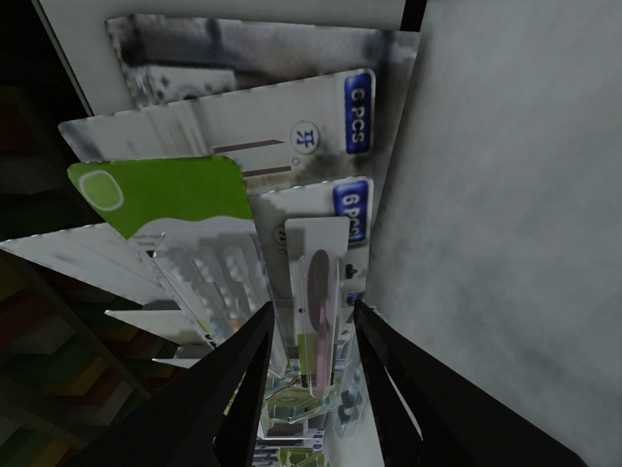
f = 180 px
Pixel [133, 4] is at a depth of 13.3 cm.
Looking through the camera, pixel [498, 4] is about 8.1 cm away.
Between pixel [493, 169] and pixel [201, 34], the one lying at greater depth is pixel [201, 34].
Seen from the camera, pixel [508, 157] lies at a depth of 7.4 cm.
